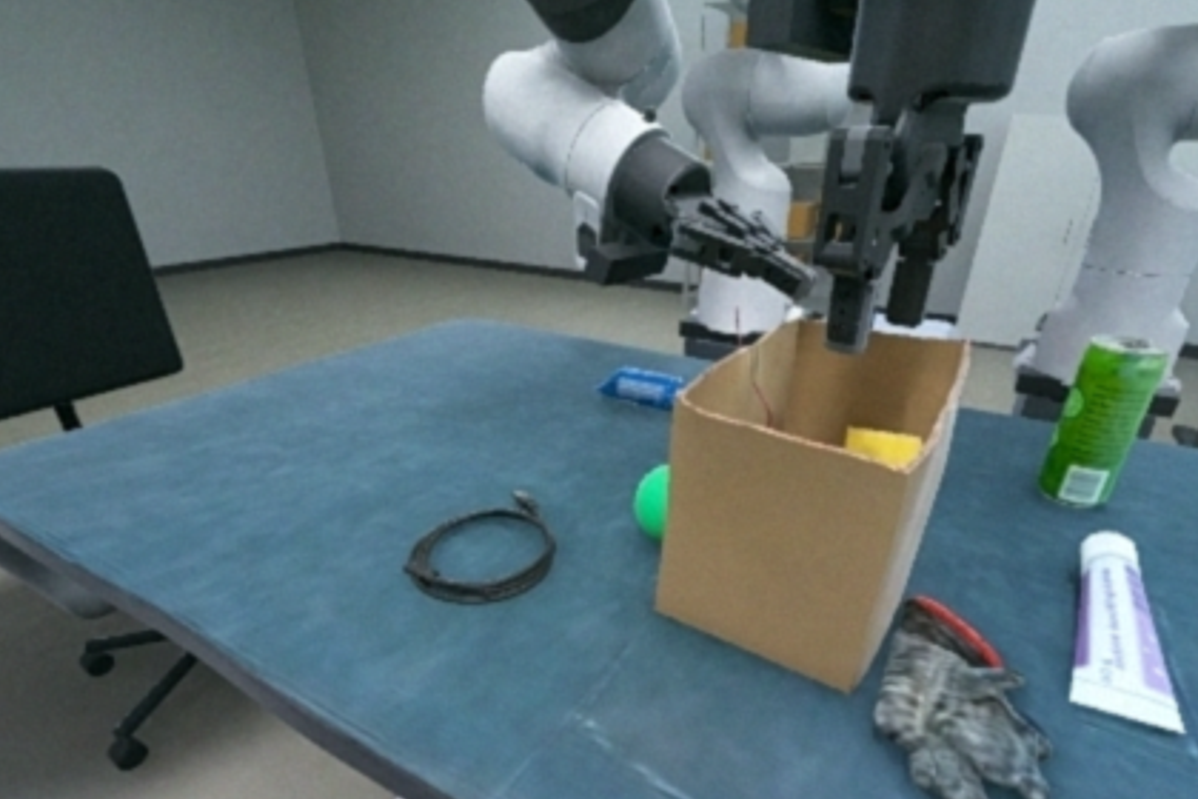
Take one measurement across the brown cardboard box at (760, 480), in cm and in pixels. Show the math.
Physical span ≈ 15.8 cm
Opposite edges: (670, 459), (926, 521)
Span in pixels = √((926 - 670)² + (521 - 459)²) = 263 px
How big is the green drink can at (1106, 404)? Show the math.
Physical span ≈ 14.9 cm
Opposite edges: (1067, 504), (1134, 337)
Span in pixels = √((1134 - 1067)² + (504 - 337)²) = 180 px
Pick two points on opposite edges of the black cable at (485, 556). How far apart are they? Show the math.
Physical span ≈ 10.6 cm
Opposite edges: (416, 587), (549, 528)
Span in pixels = √((549 - 416)² + (587 - 528)²) = 145 px
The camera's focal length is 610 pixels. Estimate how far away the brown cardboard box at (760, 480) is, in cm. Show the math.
Distance = focal length × physical span / span in pixels = 610 × 15.8 / 263 = 36.6 cm
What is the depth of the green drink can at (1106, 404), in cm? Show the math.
Distance = focal length × physical span / span in pixels = 610 × 14.9 / 180 = 50.5 cm
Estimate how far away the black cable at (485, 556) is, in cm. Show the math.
Distance = focal length × physical span / span in pixels = 610 × 10.6 / 145 = 44.6 cm
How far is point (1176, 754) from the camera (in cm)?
32.8
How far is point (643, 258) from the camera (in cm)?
55.2
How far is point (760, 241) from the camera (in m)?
0.473
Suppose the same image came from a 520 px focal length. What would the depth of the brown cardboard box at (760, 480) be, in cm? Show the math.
Distance = focal length × physical span / span in pixels = 520 × 15.8 / 263 = 31.2 cm
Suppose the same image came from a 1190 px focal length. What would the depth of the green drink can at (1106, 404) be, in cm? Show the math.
Distance = focal length × physical span / span in pixels = 1190 × 14.9 / 180 = 98.5 cm
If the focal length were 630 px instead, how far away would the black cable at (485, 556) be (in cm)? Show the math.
Distance = focal length × physical span / span in pixels = 630 × 10.6 / 145 = 46.1 cm
